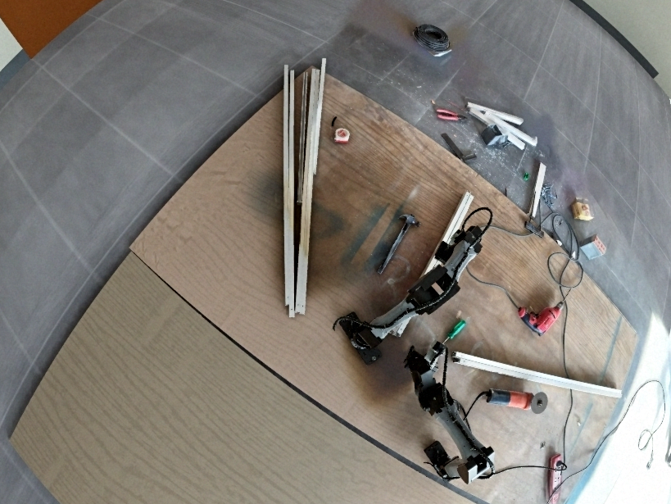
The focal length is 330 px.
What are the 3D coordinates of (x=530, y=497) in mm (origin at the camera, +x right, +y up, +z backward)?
(956, -1144, -1078)

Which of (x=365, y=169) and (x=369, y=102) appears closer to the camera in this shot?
(x=365, y=169)

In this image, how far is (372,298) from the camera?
4.083 ft

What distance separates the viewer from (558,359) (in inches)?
49.97

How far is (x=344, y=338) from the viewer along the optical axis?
119.3 cm

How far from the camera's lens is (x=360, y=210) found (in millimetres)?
1335

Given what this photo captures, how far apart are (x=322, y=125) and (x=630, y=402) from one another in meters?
2.31

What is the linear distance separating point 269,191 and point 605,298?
1.82m

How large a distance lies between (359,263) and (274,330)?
411 mm

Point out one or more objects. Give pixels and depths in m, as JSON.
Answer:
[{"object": "long white profile", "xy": [491, 367], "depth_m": 1.181}]

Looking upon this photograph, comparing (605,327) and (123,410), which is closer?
(123,410)

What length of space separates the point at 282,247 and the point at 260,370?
474 mm

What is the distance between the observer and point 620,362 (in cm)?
130.8

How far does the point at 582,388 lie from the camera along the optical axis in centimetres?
120.1

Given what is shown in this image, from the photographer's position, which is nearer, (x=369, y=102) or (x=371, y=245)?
(x=371, y=245)

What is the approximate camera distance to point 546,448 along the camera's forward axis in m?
1.15

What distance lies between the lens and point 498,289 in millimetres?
1319

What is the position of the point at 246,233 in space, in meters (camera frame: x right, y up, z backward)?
(-0.347, 0.074, -1.254)
